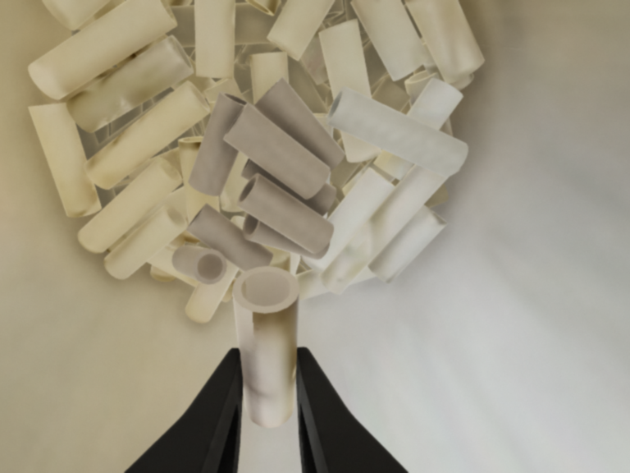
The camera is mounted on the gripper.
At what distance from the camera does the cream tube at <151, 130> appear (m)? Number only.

0.155

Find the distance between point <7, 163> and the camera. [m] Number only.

0.145

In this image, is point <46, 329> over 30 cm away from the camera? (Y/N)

N

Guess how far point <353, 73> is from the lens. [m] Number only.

0.157

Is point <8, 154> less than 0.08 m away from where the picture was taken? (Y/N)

N

